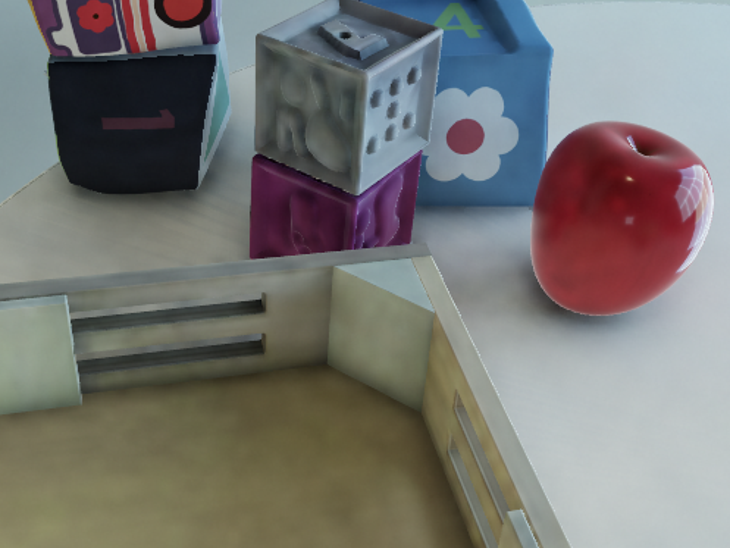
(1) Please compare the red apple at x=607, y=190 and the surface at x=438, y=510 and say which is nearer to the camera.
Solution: the surface at x=438, y=510
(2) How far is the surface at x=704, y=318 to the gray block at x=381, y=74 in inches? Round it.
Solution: 7 inches
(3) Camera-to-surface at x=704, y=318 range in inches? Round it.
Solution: 18 inches
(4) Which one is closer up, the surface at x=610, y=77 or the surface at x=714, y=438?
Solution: the surface at x=714, y=438
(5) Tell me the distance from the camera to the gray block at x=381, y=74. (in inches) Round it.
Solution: 15 inches
